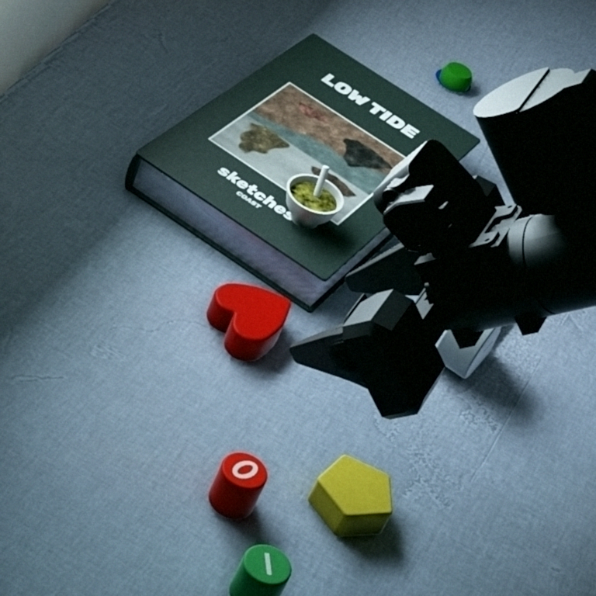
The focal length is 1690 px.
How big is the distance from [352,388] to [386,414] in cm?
18.3

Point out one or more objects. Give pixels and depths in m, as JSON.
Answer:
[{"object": "red heart", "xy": [231, 314], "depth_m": 1.094}, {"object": "red cylinder", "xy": [246, 486], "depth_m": 0.974}, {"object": "small white bowl", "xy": [315, 195], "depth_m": 1.156}, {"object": "green toy", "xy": [455, 73], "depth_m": 1.405}, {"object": "yellow block", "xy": [353, 489], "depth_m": 1.012}]

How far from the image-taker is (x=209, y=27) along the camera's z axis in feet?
4.481

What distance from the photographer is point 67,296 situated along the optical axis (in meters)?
1.084

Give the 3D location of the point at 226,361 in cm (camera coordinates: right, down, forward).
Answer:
(-4.6, 4.1, 108.8)

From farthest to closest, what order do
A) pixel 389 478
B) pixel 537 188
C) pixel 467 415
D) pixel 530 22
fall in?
pixel 530 22
pixel 467 415
pixel 389 478
pixel 537 188

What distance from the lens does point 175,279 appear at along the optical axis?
1.130 metres

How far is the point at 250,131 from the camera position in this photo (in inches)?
48.11

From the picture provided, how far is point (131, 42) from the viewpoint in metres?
1.315

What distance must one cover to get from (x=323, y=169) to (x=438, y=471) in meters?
0.223

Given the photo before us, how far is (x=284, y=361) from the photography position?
3.629ft

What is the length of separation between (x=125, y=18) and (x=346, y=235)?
0.976 ft

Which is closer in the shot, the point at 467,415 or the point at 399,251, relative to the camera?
the point at 399,251

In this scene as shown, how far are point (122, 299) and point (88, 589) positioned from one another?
0.237 meters

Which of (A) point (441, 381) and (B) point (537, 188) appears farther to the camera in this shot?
(A) point (441, 381)

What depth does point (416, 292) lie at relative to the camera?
41.28 inches

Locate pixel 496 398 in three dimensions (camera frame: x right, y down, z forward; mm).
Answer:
(135, 68, 1147)

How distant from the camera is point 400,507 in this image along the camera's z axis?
3.424 feet
